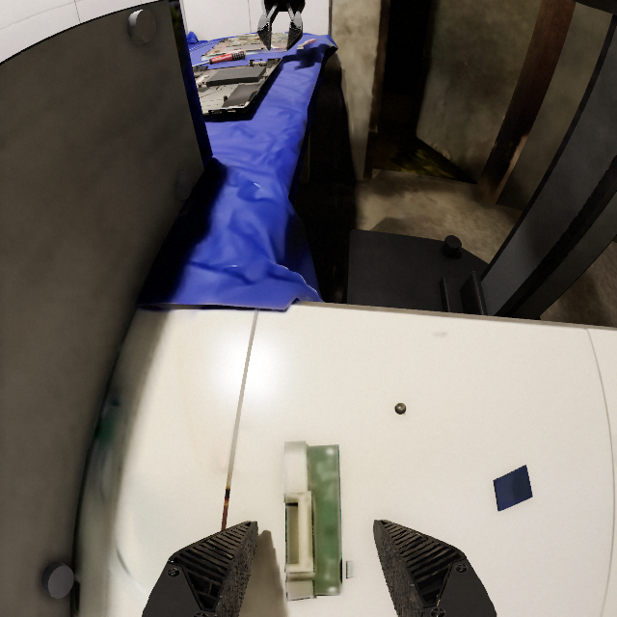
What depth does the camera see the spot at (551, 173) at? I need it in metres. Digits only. 0.366
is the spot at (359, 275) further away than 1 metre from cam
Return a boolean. false
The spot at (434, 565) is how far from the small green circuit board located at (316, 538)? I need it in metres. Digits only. 0.075
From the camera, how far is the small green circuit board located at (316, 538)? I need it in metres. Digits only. 0.134
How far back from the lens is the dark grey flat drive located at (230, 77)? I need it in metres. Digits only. 0.446
